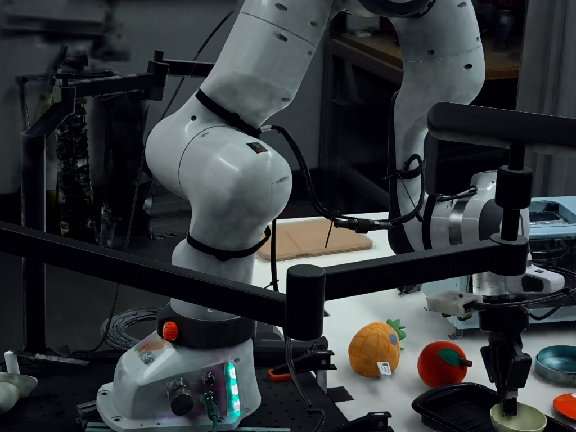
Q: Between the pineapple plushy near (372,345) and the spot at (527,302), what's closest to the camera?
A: the spot at (527,302)
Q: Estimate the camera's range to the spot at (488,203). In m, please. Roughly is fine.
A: 1.7 m
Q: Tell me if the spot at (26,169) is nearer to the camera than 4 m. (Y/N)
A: Y
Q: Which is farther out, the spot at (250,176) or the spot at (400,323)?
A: the spot at (400,323)
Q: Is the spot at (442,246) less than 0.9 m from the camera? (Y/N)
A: N
